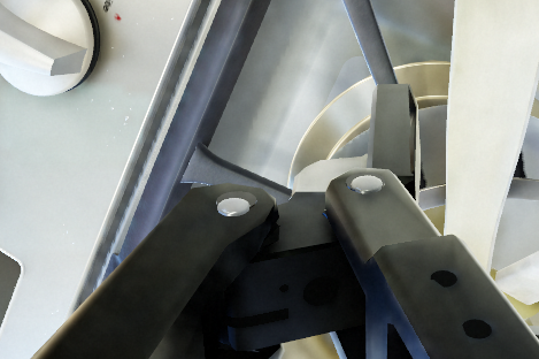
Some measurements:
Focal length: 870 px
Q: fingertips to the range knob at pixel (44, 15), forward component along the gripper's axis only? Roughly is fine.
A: The gripper's remaining advance to be level with the range knob at pixel (44, 15) is 19cm.
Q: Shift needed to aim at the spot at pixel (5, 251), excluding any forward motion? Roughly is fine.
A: Along its own axes, the gripper should go toward the spot at pixel (5, 251) by 21cm left and 16cm down.
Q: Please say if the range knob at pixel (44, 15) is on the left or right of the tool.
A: Relative to the end effector, the range knob at pixel (44, 15) falls on the left.
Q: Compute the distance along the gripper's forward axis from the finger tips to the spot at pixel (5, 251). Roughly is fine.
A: Looking down the gripper's axis, the fingertips are behind the spot at pixel (5, 251) by 19cm.
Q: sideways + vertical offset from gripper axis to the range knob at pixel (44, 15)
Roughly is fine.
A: The alignment correction needed for the range knob at pixel (44, 15) in the gripper's own frame is 17cm left and 4cm down.
